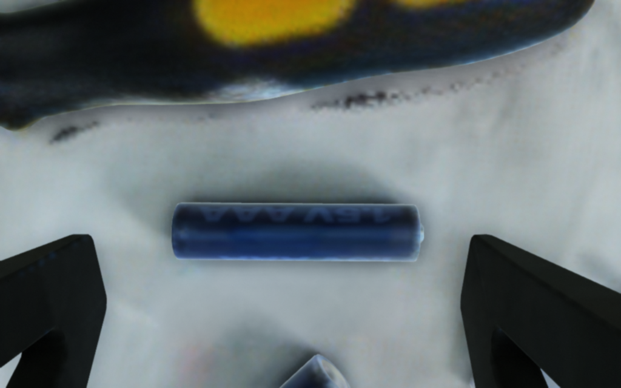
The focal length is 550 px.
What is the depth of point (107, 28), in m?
0.082
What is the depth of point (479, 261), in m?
0.080
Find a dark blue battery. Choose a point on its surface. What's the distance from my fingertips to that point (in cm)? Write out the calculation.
Where the fingertips would meet: at (282, 268), depth: about 8.7 cm
Dark blue battery: at (360, 239), depth: about 9.4 cm
Ahead = object depth - fingertip depth = 9.4 - 8.7 = 0.7 cm
Right of the fingertips: about 1.3 cm
Down from the fingertips: about -0.4 cm
Total distance = sqrt(ahead^2 + right^2 + down^2) = sqrt(0.7^2 + 1.3^2 + (-0.4)^2) = 1.5 cm
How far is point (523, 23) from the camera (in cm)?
7.9
